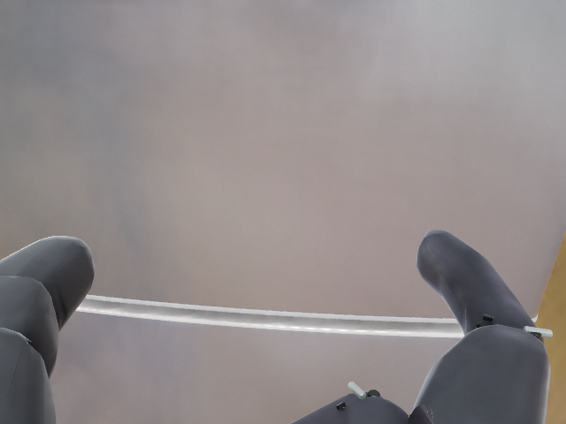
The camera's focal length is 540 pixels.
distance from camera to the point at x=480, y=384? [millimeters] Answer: ~104 millimetres
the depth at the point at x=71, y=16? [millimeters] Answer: ~324 millimetres
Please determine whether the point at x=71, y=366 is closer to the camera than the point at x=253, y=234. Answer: no
